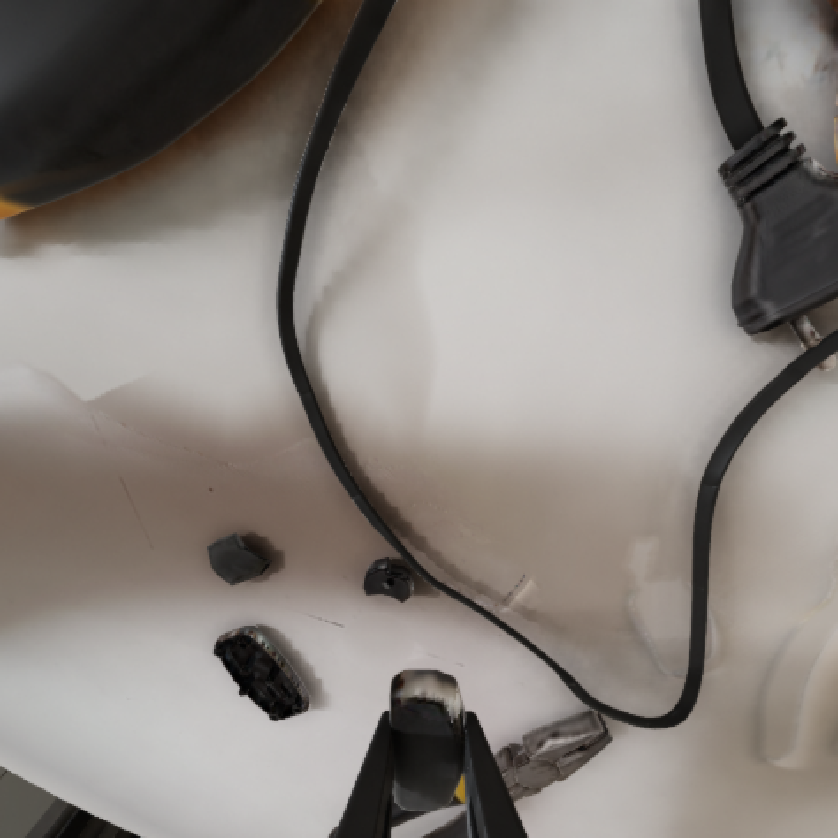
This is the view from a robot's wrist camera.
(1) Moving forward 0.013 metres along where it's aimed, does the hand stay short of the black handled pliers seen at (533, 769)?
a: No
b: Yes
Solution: b
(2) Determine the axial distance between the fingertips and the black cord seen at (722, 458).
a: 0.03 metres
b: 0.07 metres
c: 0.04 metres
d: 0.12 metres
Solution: a
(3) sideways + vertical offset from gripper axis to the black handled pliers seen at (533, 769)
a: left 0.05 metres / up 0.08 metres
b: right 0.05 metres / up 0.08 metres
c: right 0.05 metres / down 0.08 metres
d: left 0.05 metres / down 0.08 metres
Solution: c
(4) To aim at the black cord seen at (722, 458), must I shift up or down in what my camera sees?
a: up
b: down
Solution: a
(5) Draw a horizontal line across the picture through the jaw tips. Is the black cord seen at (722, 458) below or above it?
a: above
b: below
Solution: a
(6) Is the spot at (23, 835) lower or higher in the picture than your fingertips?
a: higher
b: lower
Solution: b
